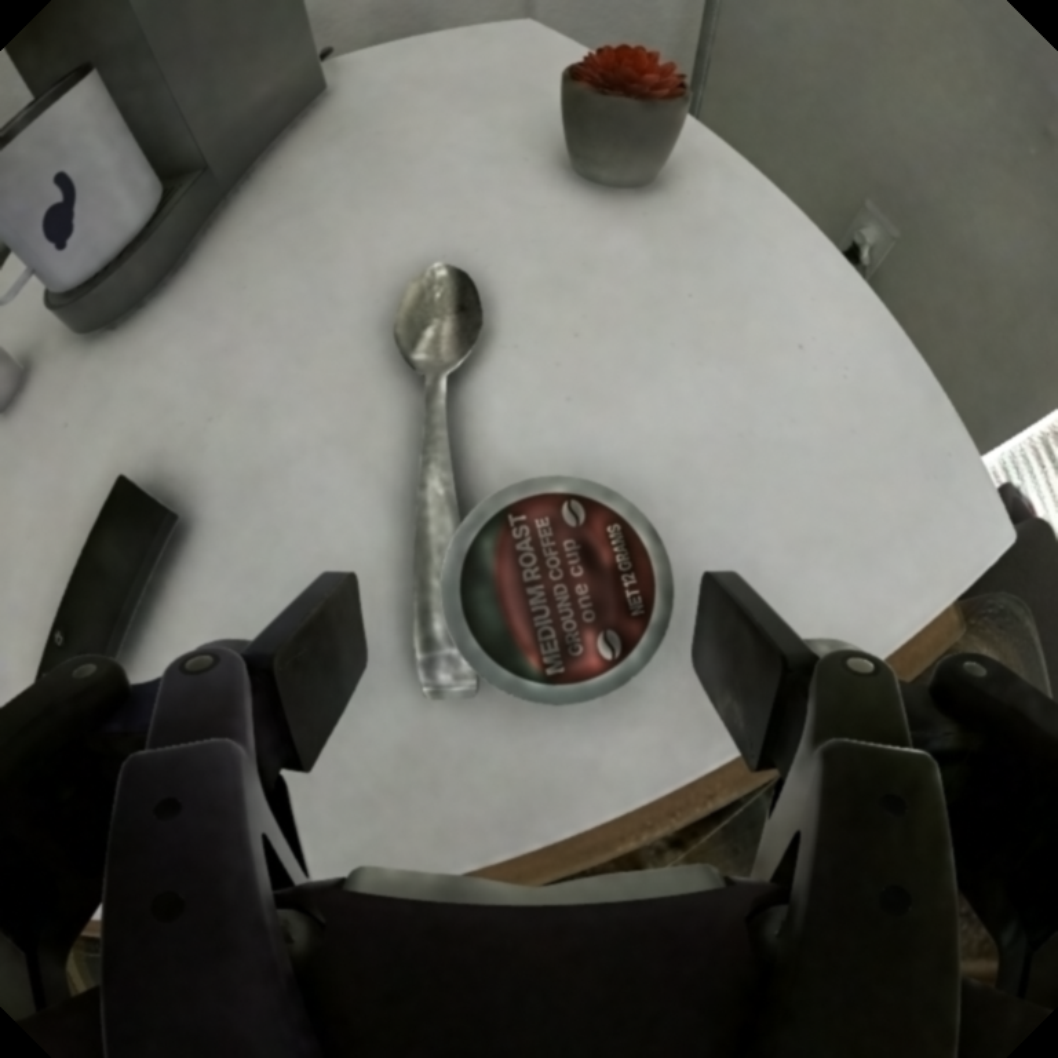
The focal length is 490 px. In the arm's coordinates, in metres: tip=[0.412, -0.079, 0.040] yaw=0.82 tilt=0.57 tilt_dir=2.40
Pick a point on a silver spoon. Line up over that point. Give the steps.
Silver spoon: pixel (424, 340)
Going straight down, the gripper lands at: (530, 622)
Error right in the picture ≈ -0.039 m
Error up in the picture ≈ 0.100 m
Picture right, in the arm's axes = (cos(yaw), sin(yaw)) = (cos(0.82), sin(0.82)) = (0.682, 0.731)
Picture up, in the arm's axes = (-sin(yaw), cos(yaw)) = (-0.731, 0.682)
Move = error right * picture right + error up * picture up = -0.039 * (0.682, 0.731) + 0.100 * (-0.731, 0.682) = (-0.100, 0.040) m
Target = tip + move = (0.412, -0.079) + (-0.100, 0.040) = (0.312, -0.039) m
Distance to move = sqrt((-0.100)^2 + 0.040^2) = 0.108 m
Already lined up (within 0.02 m)? 0.108 >= 0.02, so no
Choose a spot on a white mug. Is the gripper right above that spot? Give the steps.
White mug: pixel (70, 223)
Going straight down, the gripper lands at: (530, 622)
Error right in the picture ≈ -0.215 m
Error up in the picture ≈ 0.158 m
Picture right, in the arm's axes = (cos(yaw), sin(yaw)) = (cos(0.82), sin(0.82)) = (0.682, 0.731)
Picture up, in the arm's axes = (-sin(yaw), cos(yaw)) = (-0.731, 0.682)
Move = error right * picture right + error up * picture up = -0.215 * (0.682, 0.731) + 0.158 * (-0.731, 0.682) = (-0.262, -0.049) m
Target = tip + move = (0.412, -0.079) + (-0.262, -0.049) = (0.150, -0.128) m
Distance to move = sqrt((-0.262)^2 + (-0.049)^2) = 0.267 m
Lined up (within 0.02 m)? 0.267 >= 0.02, so no
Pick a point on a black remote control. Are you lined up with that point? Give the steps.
Black remote control: pixel (121, 582)
Going straight down, the gripper lands at: (530, 622)
Error right in the picture ≈ -0.146 m
Error up in the picture ≈ 0.005 m
Picture right, in the arm's axes = (cos(yaw), sin(yaw)) = (cos(0.82), sin(0.82)) = (0.682, 0.731)
Picture up, in the arm's axes = (-sin(yaw), cos(yaw)) = (-0.731, 0.682)
Move = error right * picture right + error up * picture up = -0.146 * (0.682, 0.731) + 0.005 * (-0.731, 0.682) = (-0.103, -0.103) m
Target = tip + move = (0.412, -0.079) + (-0.103, -0.103) = (0.309, -0.182) m
Distance to move = sqrt((-0.103)^2 + (-0.103)^2) = 0.146 m
Lined up (within 0.02 m)? 0.146 >= 0.02, so no
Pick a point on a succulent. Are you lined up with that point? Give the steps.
Succulent: pixel (619, 116)
Going straight down, the gripper lands at: (530, 622)
Error right in the picture ≈ 0.039 m
Error up in the picture ≈ 0.199 m
Picture right, in the arm's axes = (cos(yaw), sin(yaw)) = (cos(0.82), sin(0.82)) = (0.682, 0.731)
Picture up, in the arm's axes = (-sin(yaw), cos(yaw)) = (-0.731, 0.682)
Move = error right * picture right + error up * picture up = 0.039 * (0.682, 0.731) + 0.199 * (-0.731, 0.682) = (-0.119, 0.164) m
Target = tip + move = (0.412, -0.079) + (-0.119, 0.164) = (0.293, 0.085) m
Distance to move = sqrt((-0.119)^2 + 0.164^2) = 0.203 m
Lined up (within 0.02 m)? 0.203 >= 0.02, so no
